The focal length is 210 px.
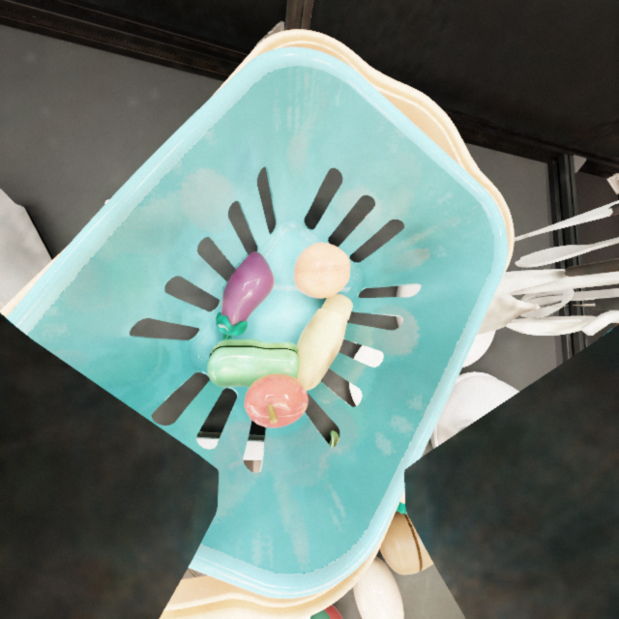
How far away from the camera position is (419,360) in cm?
13.0

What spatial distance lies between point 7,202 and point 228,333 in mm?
192

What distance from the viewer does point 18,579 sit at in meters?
0.021

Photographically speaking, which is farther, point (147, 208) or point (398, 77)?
point (398, 77)

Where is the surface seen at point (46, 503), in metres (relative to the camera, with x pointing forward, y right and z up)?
(0.024, -0.029, -0.022)

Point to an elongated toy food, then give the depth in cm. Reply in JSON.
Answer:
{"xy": [323, 329], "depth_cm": 18.7}

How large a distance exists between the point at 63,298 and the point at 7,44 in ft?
0.998

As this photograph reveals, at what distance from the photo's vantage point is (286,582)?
8.8 centimetres

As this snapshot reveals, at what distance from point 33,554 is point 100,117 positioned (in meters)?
0.318

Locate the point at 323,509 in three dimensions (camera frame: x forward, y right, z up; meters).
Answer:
(0.116, 0.008, -0.110)

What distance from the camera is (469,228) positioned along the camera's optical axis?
139 millimetres

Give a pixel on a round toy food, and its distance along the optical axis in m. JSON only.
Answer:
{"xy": [317, 266], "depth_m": 0.180}

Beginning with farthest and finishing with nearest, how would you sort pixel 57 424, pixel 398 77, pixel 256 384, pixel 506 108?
pixel 506 108, pixel 398 77, pixel 256 384, pixel 57 424

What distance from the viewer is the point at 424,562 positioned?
193 mm

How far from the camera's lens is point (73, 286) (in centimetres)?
8.1

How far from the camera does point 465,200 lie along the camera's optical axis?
0.433ft

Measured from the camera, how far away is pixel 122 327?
113mm

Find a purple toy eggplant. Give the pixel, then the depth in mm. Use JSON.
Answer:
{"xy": [241, 289], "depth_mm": 175}

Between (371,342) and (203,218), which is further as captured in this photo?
(371,342)

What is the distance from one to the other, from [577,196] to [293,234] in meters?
0.487
